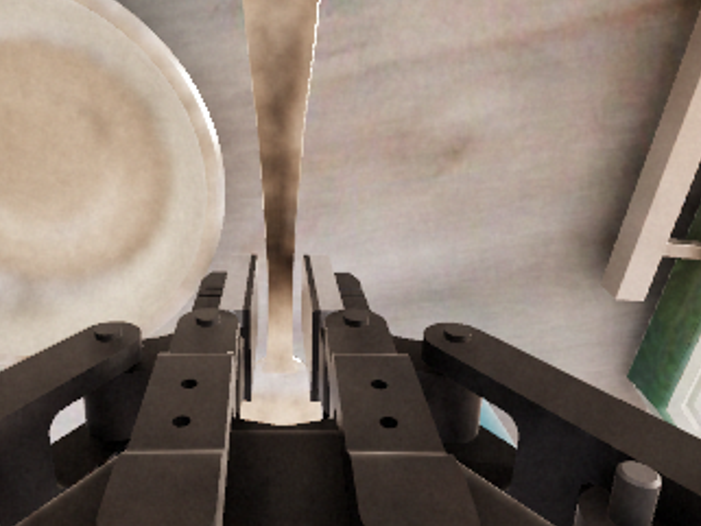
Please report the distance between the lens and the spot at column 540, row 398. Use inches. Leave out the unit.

3.9

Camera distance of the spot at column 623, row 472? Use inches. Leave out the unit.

3.3

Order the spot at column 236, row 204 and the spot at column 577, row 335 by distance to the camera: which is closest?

spot at column 236, row 204

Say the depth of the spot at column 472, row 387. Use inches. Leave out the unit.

4.2

